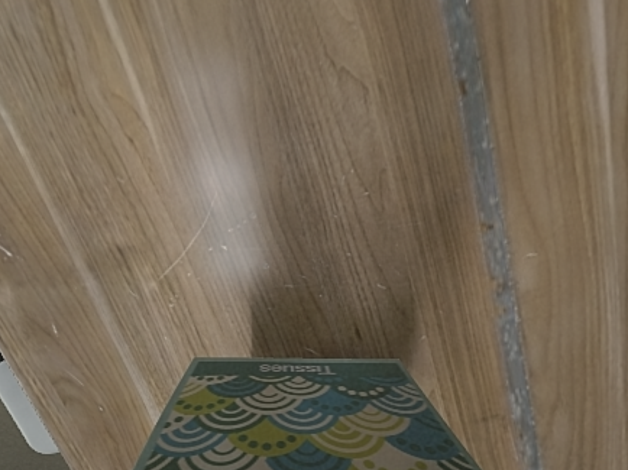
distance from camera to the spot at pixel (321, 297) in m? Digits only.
0.273
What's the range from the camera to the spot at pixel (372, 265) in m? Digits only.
0.275
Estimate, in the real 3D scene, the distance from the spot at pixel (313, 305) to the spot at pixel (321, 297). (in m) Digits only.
0.011
